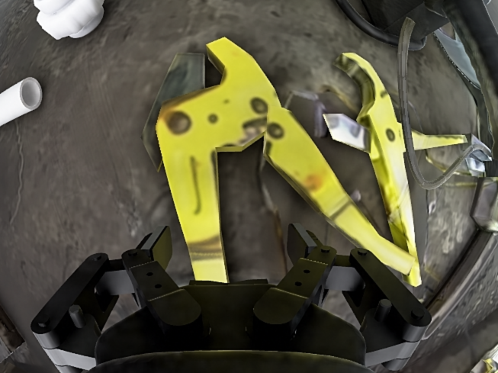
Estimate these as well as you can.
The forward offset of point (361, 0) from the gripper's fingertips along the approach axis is 5cm.
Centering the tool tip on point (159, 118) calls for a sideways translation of 4cm left.
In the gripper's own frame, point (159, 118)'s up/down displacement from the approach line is 8cm up.
